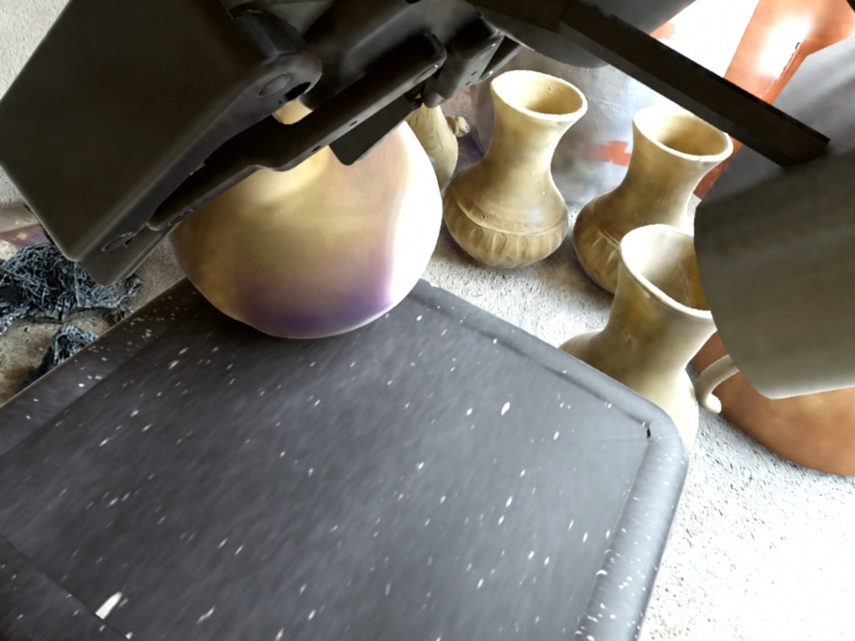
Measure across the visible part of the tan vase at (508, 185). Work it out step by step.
Physical size ≈ 25.0 cm
Endpoints: (496, 267), (527, 71)
Size in pixels = √((527 − 496)² + (267 − 71)²) = 198 px
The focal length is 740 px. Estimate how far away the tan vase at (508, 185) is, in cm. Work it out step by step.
Depth = focal length × physical size / size in pixels = 740 × 25.0 / 198 = 93.4 cm
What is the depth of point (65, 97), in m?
0.111
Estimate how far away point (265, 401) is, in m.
0.406
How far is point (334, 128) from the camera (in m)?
0.145
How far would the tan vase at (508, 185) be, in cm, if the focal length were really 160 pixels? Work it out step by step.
Depth = focal length × physical size / size in pixels = 160 × 25.0 / 198 = 20.2 cm
